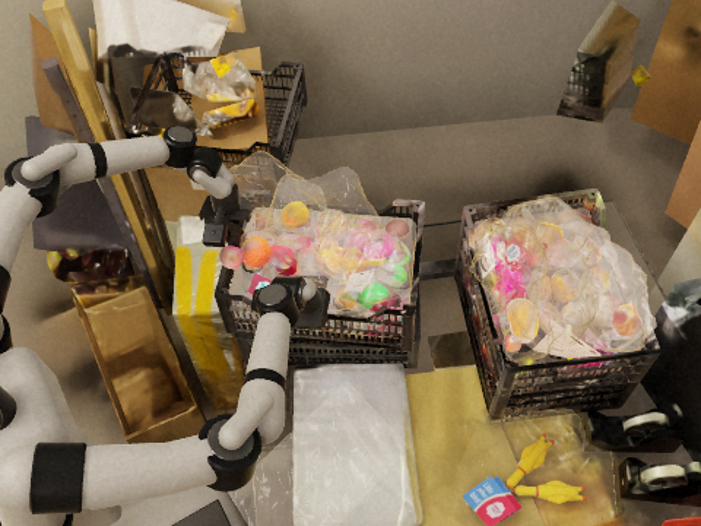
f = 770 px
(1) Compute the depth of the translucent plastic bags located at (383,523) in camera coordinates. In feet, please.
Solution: around 5.0ft
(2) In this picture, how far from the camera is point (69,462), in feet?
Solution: around 3.1ft
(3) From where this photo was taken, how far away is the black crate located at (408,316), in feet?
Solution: around 4.7ft
